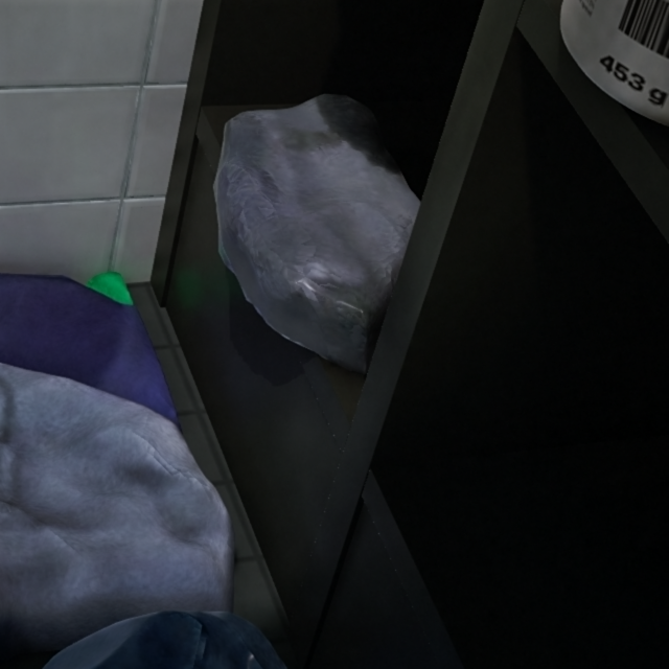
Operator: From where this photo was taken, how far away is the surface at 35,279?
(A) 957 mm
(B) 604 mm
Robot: A
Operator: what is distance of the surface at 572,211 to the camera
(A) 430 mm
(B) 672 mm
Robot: B
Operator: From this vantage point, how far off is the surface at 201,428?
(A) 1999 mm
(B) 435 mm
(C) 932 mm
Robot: C
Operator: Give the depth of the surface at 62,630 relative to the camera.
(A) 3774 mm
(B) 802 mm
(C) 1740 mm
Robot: B
